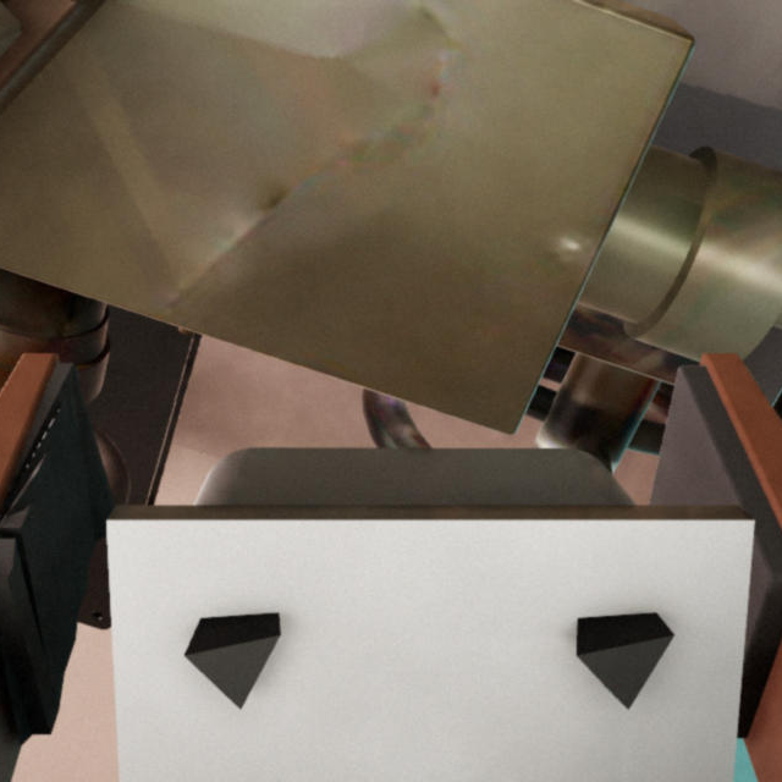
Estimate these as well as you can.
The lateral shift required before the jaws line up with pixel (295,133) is 0.018m to the left.
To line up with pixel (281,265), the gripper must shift left.
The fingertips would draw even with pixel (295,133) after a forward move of 0.151m.
